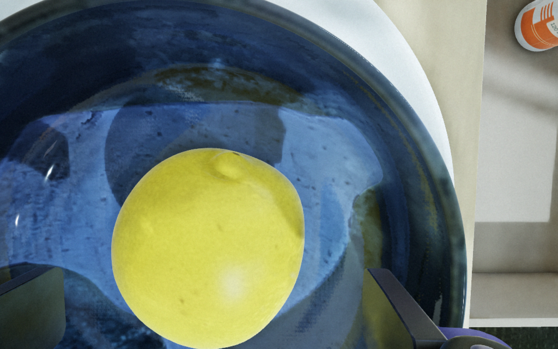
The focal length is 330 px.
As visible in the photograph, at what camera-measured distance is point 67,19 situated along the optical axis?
0.10 metres

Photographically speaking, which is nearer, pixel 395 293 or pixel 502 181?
pixel 395 293

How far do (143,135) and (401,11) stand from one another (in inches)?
5.52

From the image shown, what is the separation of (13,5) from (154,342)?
171 mm

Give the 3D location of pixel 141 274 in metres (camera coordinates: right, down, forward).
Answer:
(-0.040, 0.029, 0.096)

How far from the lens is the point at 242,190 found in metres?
0.10

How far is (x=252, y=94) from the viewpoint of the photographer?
13.7cm

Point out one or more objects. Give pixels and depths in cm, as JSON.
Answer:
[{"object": "lemon", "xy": [179, 233], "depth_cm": 9.1}]

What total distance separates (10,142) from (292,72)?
0.11 metres

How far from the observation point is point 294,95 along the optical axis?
0.13 m

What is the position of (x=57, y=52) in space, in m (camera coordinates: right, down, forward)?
(-0.072, -0.040, 0.106)

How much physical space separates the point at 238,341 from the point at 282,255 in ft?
0.11

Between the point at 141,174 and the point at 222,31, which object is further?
the point at 141,174

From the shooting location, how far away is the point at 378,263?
141 mm

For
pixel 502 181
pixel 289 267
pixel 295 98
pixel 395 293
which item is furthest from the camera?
pixel 502 181

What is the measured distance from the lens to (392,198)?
128mm

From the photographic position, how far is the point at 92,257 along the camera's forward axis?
150 mm

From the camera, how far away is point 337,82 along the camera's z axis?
107 mm
